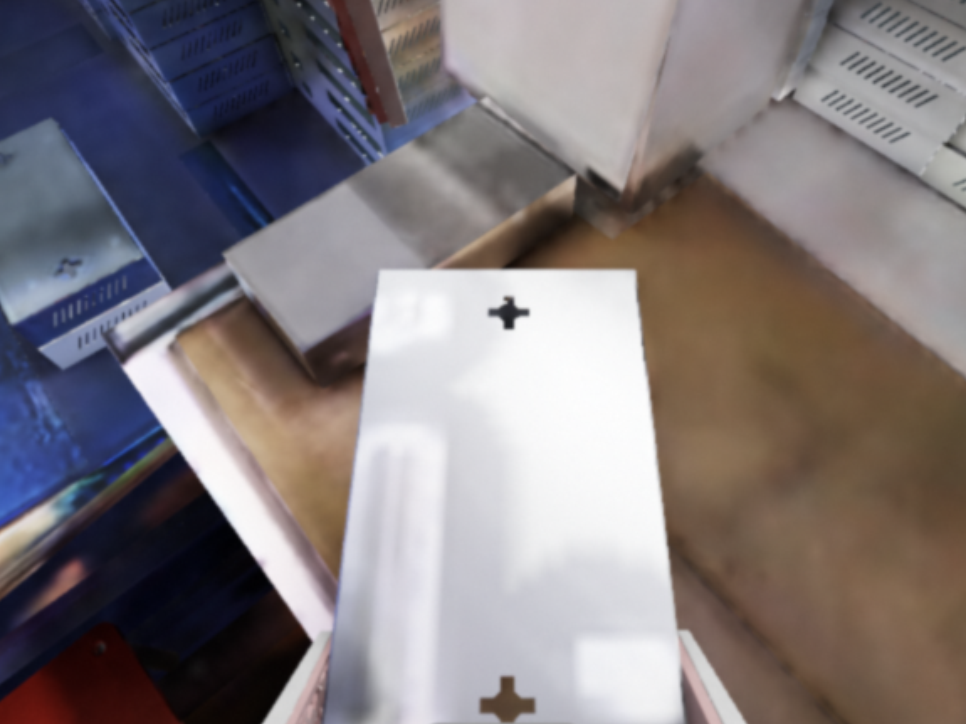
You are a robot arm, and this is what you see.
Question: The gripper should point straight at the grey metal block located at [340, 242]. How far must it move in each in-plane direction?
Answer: left by 8.2 cm; up by 12.8 cm

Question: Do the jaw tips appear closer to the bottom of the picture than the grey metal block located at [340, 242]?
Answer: yes

